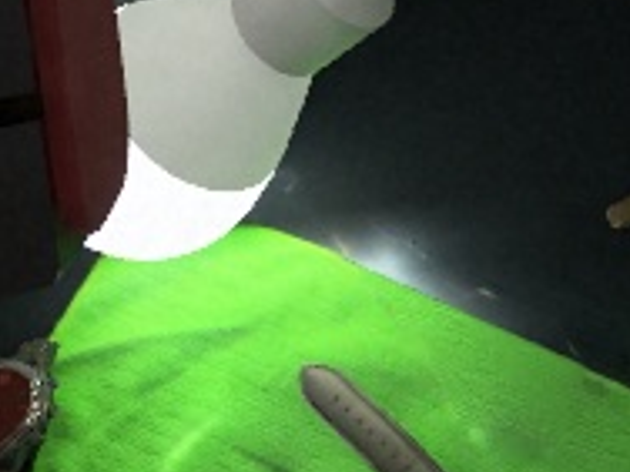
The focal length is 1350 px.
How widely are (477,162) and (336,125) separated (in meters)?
0.067

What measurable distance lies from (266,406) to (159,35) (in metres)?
0.154

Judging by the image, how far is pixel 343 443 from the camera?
49.1cm

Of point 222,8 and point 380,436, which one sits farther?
point 380,436

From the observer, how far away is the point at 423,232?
514 mm

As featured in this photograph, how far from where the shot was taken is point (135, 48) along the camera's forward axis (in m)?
0.430

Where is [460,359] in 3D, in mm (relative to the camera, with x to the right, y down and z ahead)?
(52, 44, 483)

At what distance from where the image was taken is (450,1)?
1.821 ft

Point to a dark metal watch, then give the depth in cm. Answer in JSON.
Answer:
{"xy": [25, 396], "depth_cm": 53.9}

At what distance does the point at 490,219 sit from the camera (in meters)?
0.503

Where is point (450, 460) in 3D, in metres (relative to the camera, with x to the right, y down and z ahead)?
(0.047, 0.077, 0.469)

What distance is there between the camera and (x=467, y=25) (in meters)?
0.546

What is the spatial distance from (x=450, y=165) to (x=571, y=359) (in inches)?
3.82

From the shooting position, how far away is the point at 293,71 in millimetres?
417

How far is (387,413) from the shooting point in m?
0.485

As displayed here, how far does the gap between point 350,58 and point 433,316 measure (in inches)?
5.04
